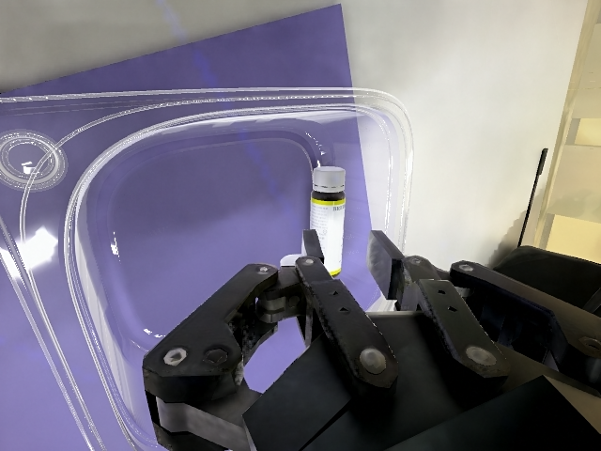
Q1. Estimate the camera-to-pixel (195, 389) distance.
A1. 7.1 centimetres

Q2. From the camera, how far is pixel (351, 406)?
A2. 6.6 centimetres

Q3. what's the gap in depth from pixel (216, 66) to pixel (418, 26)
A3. 9.8 centimetres

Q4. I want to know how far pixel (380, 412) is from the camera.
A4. 6.5 centimetres

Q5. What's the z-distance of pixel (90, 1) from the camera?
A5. 11.6 centimetres

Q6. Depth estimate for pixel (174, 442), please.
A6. 7.6 centimetres

